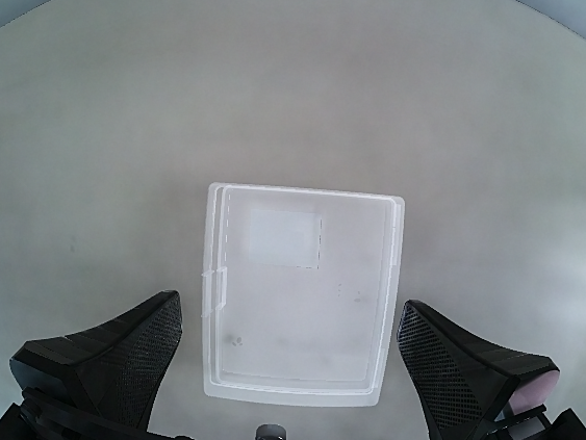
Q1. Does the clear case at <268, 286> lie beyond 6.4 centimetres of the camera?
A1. yes

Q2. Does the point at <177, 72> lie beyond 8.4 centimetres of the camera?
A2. yes

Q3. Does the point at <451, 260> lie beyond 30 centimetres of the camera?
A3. no

